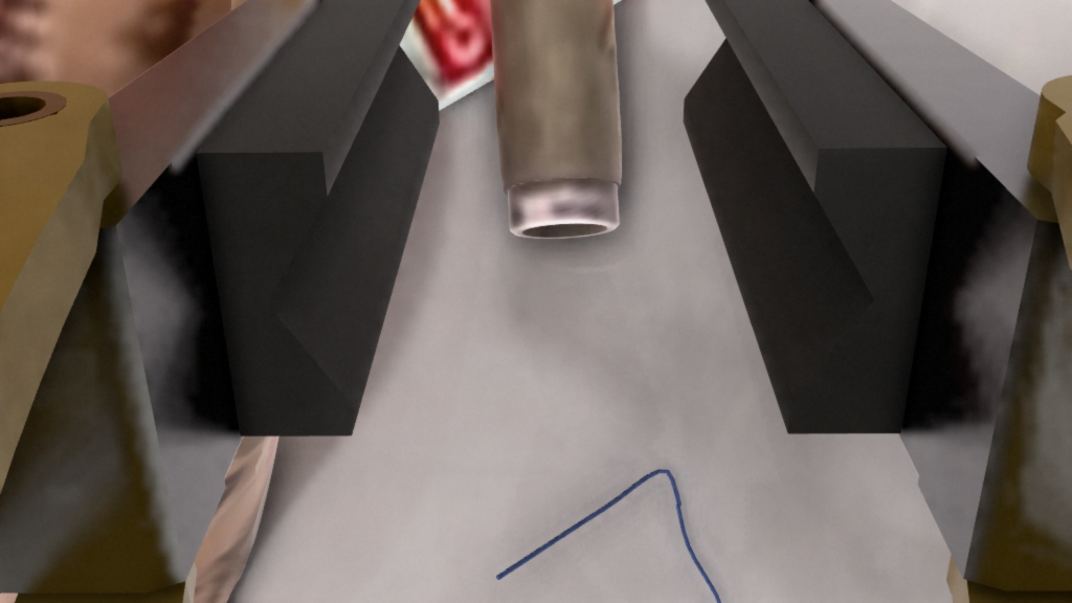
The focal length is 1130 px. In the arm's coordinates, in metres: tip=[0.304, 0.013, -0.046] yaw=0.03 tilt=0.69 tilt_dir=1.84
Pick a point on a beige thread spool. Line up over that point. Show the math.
Beige thread spool: pixel (567, 170)
Going straight down, the gripper lands at: (594, 112)
Offset right in the image ≈ -0.004 m
Offset up in the image ≈ -0.008 m
Image right, in the arm's axes = (cos(yaw), sin(yaw)) = (cos(0.03), sin(0.03)) = (1.000, 0.030)
Image up, in the arm's axes = (-sin(yaw), cos(yaw)) = (-0.030, 1.000)
Move = offset right · image right + offset up · image up = -0.004 · (1.000, 0.030) + (-0.008) · (-0.030, 1.000) = (-0.004, -0.008) m
Target = tip + move = (0.304, 0.013) + (-0.004, -0.008) = (0.300, 0.005) m
Distance to move = √((-0.004)² + (-0.008)²) = 0.009 m
Already lined up (within 0.02 m)? 0.009 < 0.02, so yes
